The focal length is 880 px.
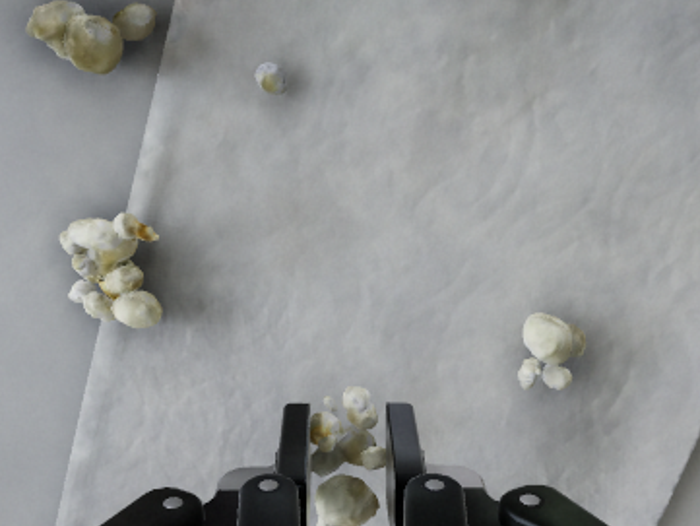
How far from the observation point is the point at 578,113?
0.780 feet

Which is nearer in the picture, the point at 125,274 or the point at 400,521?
the point at 400,521

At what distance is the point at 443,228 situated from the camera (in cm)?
24.6

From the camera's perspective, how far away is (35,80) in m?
0.23

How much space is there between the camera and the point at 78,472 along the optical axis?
26.4 cm

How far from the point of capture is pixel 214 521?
174 mm

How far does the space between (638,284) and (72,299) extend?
159 mm

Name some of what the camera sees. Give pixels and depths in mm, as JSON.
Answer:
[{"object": "popcorn", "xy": [107, 251], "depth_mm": 233}]

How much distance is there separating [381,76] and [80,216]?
0.09 m

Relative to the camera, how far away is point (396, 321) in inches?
9.99

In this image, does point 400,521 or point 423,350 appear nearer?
point 400,521

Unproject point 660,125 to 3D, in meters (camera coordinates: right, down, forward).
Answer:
(0.083, -0.037, 0.239)

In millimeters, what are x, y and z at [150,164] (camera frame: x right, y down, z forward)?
(-54, -27, 238)

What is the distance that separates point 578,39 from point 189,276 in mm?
123

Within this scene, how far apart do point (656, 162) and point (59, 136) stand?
16.2 centimetres

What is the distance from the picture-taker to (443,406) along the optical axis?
0.26m

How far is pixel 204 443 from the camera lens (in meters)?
0.26
